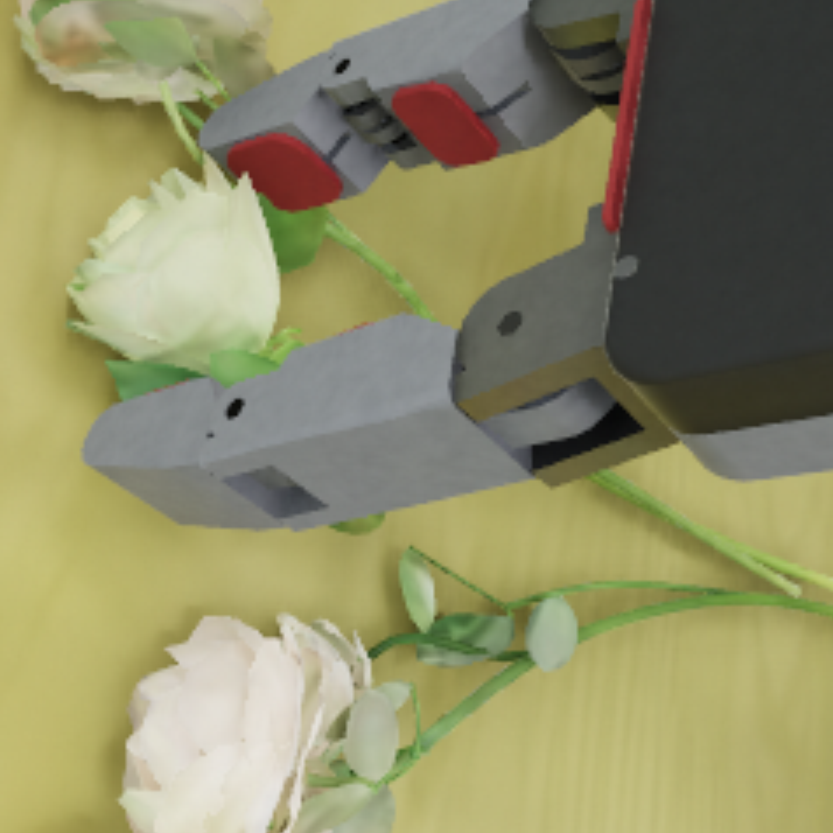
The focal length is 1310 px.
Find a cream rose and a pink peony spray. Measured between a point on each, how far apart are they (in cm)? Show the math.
Cream rose: at (215, 306), depth: about 37.1 cm
Pink peony spray: at (243, 820), depth: about 30.0 cm
Offset across the image: about 12.2 cm
Depth offset = 37.1 - 30.0 = 7.1 cm
Total distance = sqrt(offset across the image^2 + depth offset^2) = sqrt(12.2^2 + 7.1^2) = 14.1 cm
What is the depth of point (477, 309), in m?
0.275
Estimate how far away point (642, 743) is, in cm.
45.5
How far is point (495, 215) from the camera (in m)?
0.501
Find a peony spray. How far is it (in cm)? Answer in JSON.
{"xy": [148, 26], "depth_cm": 37.9}
